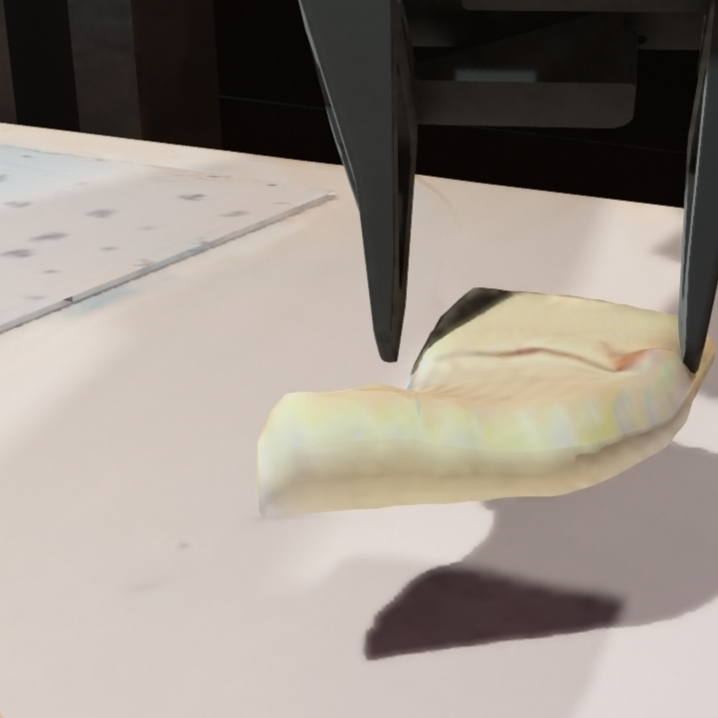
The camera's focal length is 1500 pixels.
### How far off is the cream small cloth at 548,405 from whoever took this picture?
around 10.7 in

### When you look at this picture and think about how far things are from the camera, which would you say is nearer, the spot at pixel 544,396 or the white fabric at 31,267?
the spot at pixel 544,396

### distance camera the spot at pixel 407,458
around 10.3 in

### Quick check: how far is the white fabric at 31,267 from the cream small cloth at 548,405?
around 10.1 in

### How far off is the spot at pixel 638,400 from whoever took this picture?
around 11.2 in

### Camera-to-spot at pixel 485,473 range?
around 10.5 in

